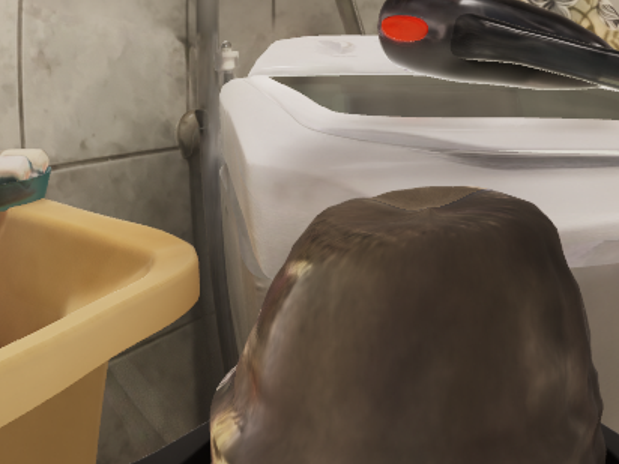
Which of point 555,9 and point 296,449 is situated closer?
point 296,449

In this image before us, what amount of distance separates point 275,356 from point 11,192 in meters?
0.546

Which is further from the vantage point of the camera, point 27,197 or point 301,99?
point 27,197

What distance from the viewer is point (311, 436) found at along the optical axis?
0.222ft

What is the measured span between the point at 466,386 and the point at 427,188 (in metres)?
0.042

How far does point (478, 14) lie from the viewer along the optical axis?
48.8 centimetres

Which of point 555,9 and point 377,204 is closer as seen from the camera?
point 377,204

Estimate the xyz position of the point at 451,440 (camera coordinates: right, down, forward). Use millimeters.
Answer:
(17, 25, 62)

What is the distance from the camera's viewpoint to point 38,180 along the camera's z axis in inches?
21.25

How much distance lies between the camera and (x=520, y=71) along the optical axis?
1.638 ft

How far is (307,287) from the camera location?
0.237ft

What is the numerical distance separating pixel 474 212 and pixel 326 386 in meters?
0.032

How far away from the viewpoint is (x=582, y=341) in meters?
0.068

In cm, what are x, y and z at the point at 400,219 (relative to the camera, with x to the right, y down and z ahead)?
(1.4, -0.2, 8.1)

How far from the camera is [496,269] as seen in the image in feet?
0.214

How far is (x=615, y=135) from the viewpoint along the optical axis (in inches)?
11.19

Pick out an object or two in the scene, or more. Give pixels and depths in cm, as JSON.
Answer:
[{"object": "teal soap dish", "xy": [32, 188], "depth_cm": 53.6}]

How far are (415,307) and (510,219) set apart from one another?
0.019 m
